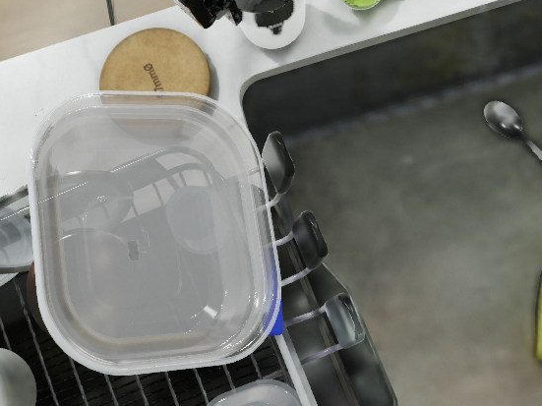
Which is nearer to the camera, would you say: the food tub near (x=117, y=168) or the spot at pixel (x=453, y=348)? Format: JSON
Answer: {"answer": "food tub near (x=117, y=168)"}
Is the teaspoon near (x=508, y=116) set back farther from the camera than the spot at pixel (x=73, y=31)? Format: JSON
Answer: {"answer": false}
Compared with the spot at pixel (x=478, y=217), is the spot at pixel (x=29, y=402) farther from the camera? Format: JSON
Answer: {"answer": false}
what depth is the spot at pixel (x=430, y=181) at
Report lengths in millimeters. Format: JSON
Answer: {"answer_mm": 915}
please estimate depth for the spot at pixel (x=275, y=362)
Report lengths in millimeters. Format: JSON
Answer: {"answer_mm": 653}
